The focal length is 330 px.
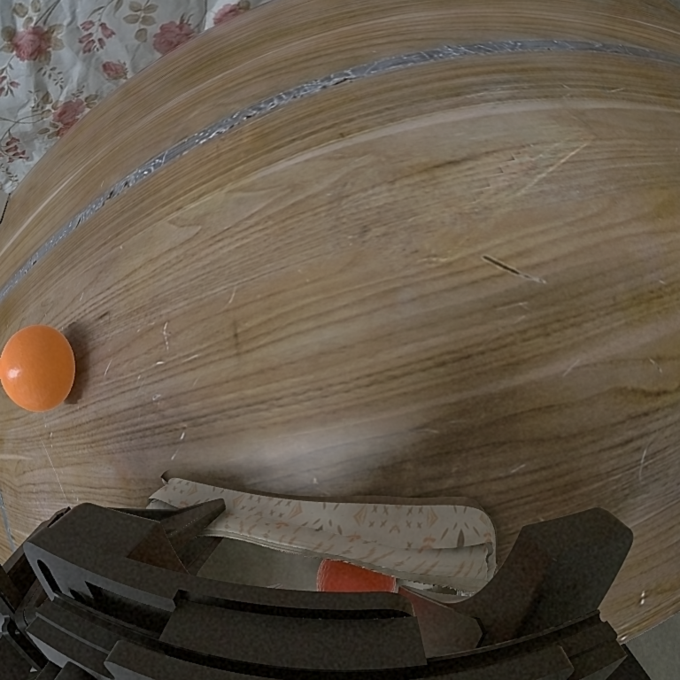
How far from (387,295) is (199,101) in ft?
0.92

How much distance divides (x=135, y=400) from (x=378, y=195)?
0.722 ft

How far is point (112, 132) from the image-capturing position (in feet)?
0.96

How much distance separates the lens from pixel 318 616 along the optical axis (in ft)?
0.10

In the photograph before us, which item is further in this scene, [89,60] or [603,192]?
[89,60]

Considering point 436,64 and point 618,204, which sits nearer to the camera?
point 618,204

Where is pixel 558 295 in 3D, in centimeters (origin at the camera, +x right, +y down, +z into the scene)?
(11.9, -2.4, 15.4)

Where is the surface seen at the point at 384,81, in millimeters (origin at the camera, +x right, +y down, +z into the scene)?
(35, -201, 203)

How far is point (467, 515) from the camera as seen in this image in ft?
0.46

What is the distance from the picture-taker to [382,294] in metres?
0.18

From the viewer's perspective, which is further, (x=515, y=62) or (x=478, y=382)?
(x=515, y=62)

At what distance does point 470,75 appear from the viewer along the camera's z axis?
0.614 ft

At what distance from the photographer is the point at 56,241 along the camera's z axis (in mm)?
284

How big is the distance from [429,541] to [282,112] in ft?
0.99

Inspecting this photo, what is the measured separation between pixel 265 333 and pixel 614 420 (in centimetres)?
20.8

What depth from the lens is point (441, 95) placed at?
0.19 m

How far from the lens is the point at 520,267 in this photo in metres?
0.16
